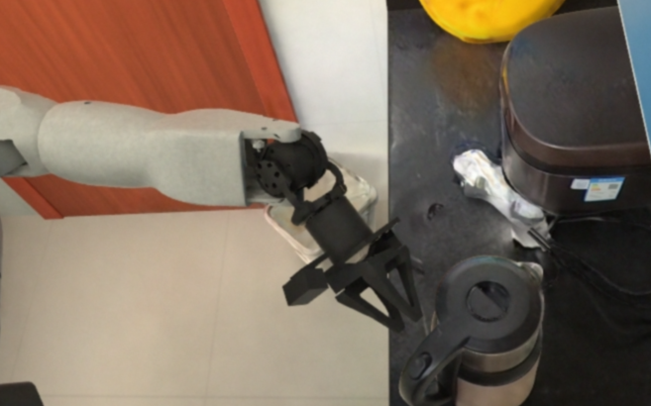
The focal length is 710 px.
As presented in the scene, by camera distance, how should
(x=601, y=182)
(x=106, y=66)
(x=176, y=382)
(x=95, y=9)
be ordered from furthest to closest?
(x=176, y=382)
(x=106, y=66)
(x=95, y=9)
(x=601, y=182)

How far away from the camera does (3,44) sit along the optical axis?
1.568 m

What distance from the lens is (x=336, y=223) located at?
0.755m

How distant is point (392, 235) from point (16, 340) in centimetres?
170.3

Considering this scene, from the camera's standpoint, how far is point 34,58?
63.32 inches

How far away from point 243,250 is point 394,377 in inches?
44.16

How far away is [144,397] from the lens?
76.83 inches

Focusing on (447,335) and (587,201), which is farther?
(587,201)

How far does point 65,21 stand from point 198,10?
0.968 ft

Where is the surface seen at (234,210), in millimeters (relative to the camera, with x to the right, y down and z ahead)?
(-285, 23, 2205)

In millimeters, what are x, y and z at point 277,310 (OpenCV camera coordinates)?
(-136, 306, 2015)

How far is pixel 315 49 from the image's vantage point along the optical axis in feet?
5.120

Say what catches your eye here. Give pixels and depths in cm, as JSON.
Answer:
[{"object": "electric kettle", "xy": [499, 343], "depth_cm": 81.8}, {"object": "white cloth", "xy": [480, 178], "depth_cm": 118.1}, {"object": "black cord", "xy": [568, 252], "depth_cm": 111.3}]

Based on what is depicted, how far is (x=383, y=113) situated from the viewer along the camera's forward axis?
5.761 feet

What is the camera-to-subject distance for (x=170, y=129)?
2.574 feet

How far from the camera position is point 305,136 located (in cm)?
78.6

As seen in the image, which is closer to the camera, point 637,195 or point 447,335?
point 447,335

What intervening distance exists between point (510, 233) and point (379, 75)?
2.004 ft
